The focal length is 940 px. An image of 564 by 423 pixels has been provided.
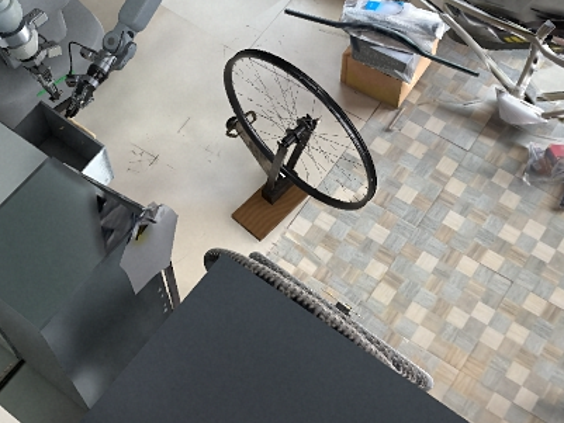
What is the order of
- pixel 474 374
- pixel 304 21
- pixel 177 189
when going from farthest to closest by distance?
pixel 304 21, pixel 177 189, pixel 474 374

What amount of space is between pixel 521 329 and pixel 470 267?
10.34 inches

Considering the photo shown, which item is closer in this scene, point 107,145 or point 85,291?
point 85,291

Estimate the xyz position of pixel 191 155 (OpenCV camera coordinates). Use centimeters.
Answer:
(-33.1, -20.7, 344.1)

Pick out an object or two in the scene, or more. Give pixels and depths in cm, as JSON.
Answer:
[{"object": "black handlebar", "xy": [377, 28], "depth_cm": 322.1}, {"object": "bicycle wheel", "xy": [269, 58], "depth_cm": 273.0}, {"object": "cardboard box", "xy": [380, 86], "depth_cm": 347.2}]

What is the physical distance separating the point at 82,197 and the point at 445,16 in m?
1.638

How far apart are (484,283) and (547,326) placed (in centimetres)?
24.4

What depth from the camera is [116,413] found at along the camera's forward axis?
2.154 metres

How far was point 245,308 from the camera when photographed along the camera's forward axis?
2272 mm

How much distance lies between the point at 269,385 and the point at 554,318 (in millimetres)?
1335

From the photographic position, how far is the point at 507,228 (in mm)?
3299

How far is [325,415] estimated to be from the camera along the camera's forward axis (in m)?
2.153

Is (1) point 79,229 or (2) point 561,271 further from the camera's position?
(2) point 561,271

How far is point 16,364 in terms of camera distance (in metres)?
3.071

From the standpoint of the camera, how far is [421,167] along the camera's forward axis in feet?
11.197

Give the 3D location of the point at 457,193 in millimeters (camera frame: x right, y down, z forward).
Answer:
(623, -66, 3364)

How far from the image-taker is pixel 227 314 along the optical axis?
2266mm

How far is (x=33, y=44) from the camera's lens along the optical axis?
93.88 inches
